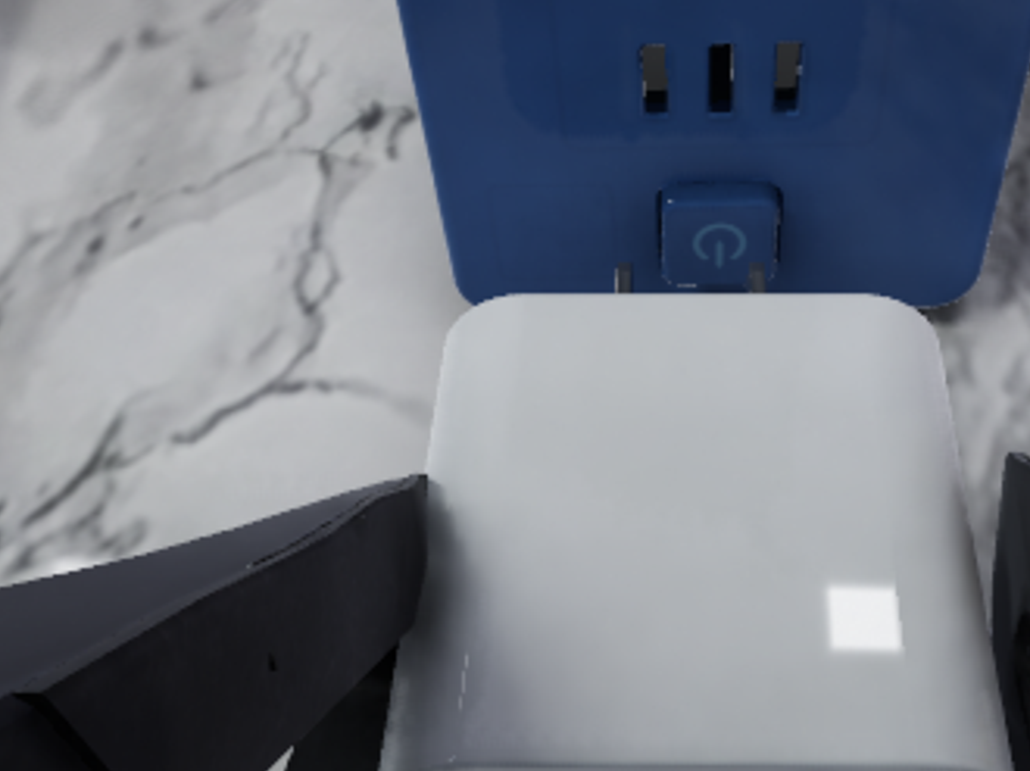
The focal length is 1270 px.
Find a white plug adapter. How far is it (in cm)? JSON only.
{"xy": [628, 694], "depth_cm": 8.2}
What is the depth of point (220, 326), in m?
0.15
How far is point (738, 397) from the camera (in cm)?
9.7
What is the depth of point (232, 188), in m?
0.16
